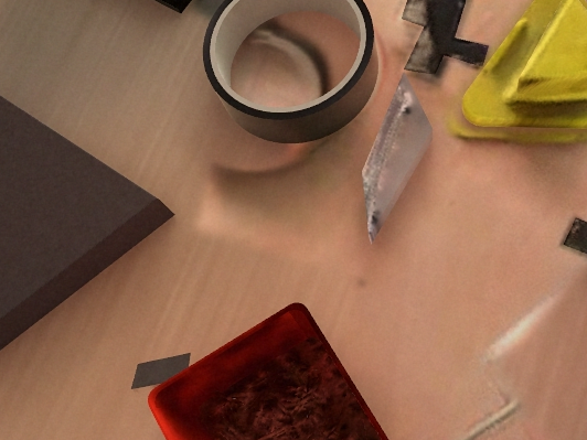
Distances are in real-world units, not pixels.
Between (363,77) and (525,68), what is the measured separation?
81mm

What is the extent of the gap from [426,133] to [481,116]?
0.030 metres

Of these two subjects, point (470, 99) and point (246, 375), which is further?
point (470, 99)

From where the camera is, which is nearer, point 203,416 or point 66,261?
point 203,416

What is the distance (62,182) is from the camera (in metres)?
0.375

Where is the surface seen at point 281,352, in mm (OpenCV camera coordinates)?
(-5, 59, 319)

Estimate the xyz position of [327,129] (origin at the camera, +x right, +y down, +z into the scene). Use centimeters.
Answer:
(1.8, -4.7, 37.6)

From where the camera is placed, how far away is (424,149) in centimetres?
36.3

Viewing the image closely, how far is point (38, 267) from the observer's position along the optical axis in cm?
36.1

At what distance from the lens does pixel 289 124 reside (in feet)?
1.191

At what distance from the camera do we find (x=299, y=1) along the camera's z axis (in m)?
0.404

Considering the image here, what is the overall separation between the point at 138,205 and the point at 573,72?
224mm

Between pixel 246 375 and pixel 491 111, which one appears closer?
pixel 246 375

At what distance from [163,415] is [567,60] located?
250mm

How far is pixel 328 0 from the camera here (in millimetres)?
393

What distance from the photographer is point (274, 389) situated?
0.313m

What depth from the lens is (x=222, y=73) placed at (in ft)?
1.267
